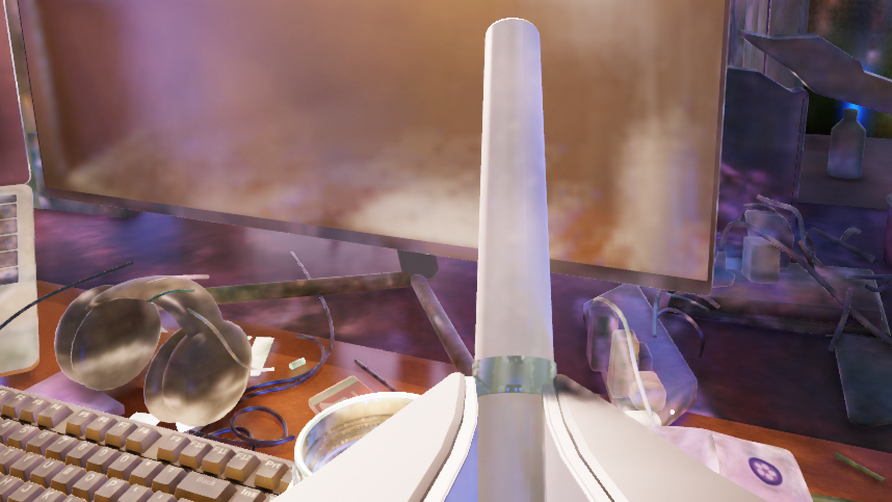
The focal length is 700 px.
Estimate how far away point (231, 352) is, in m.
0.554
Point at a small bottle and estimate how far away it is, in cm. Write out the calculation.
Location: (843, 140)
Endpoints: (843, 178), (850, 108)
Size in the image = √((850 − 843)² + (178 − 108)²) = 70 px
True size ≈ 13.4 cm
Distance = focal length × true size ÷ size in the image = 700 × 13.4 ÷ 70 = 134.0 cm
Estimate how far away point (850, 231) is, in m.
0.783
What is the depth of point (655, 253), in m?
0.514
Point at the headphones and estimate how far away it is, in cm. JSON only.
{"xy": [121, 317], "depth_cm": 61.5}
